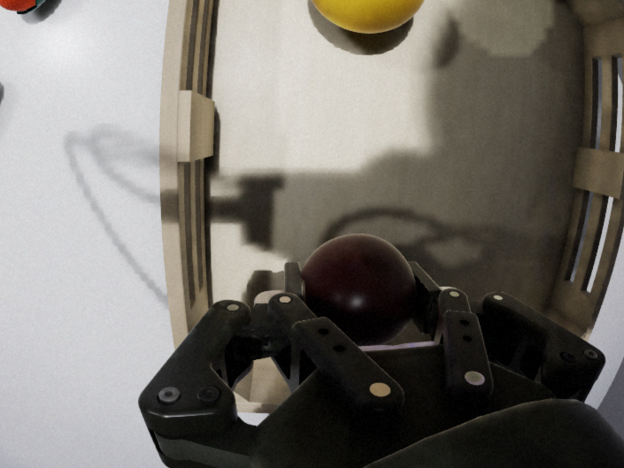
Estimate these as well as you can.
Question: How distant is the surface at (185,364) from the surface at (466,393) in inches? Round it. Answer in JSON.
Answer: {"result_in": 3}

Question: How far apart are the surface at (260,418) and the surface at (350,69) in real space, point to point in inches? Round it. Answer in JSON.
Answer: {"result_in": 10}

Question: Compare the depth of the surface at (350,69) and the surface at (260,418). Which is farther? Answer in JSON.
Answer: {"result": "surface at (260,418)"}

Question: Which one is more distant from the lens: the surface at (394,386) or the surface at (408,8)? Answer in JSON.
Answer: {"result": "surface at (408,8)"}

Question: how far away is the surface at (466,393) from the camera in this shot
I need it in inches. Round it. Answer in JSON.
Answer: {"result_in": 3}

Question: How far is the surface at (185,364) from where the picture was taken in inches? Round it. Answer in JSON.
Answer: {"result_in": 3}

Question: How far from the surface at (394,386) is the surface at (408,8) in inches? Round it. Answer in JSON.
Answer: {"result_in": 6}

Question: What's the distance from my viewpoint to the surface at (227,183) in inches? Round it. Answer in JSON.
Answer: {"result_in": 7}

